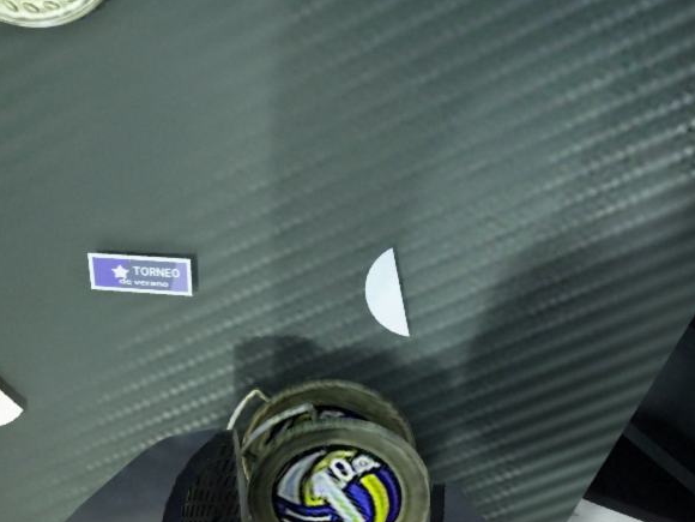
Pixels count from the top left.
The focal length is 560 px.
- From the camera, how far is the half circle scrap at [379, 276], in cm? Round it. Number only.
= 11
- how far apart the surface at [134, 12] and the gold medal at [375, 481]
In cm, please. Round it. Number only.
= 10
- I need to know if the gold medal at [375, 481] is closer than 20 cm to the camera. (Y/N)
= Y
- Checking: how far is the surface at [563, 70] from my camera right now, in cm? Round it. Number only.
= 10
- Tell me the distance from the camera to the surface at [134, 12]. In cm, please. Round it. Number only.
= 10
